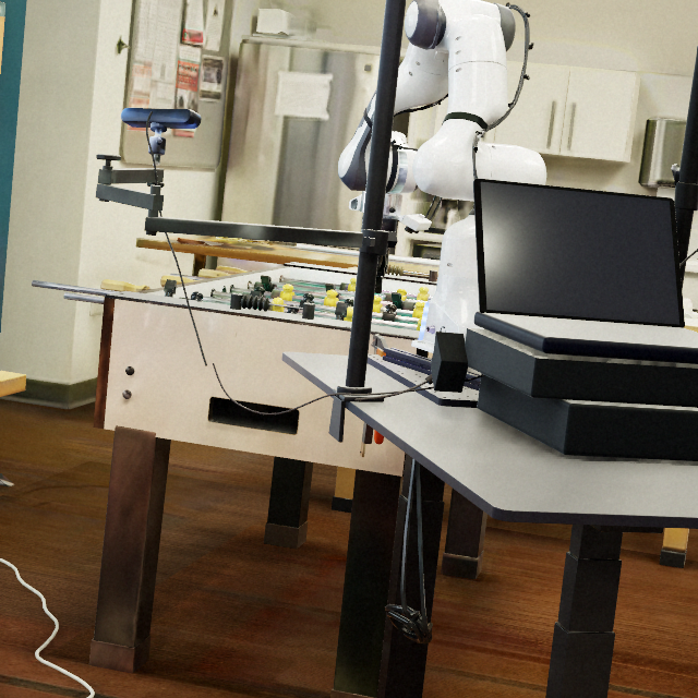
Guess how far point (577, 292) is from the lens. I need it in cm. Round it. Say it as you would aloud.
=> two hundred sixty-five centimetres
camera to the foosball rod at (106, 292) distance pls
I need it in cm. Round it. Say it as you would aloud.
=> three hundred eighty-six centimetres
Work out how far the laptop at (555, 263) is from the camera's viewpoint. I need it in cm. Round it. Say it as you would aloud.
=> two hundred sixty-five centimetres
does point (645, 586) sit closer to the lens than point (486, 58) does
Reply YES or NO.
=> NO
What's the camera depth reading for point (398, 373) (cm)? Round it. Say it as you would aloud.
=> two hundred eighty-nine centimetres
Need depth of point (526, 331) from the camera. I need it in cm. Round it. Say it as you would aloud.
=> two hundred forty-one centimetres
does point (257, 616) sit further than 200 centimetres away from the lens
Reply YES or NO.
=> YES
